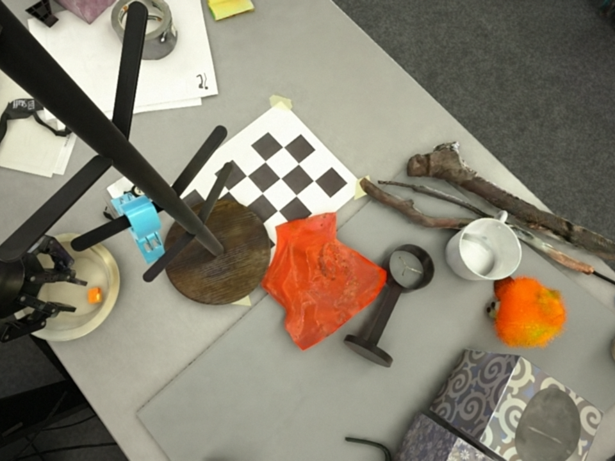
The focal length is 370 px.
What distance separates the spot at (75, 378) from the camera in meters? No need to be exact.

0.54 metres

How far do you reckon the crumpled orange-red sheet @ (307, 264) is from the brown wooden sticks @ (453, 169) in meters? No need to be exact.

0.28 metres

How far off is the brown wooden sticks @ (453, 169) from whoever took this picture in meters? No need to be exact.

0.61 metres

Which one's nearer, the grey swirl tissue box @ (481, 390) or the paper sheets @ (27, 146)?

The grey swirl tissue box

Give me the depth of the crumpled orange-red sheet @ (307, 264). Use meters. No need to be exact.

0.57 metres

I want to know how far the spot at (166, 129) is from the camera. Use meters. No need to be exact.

0.64 metres

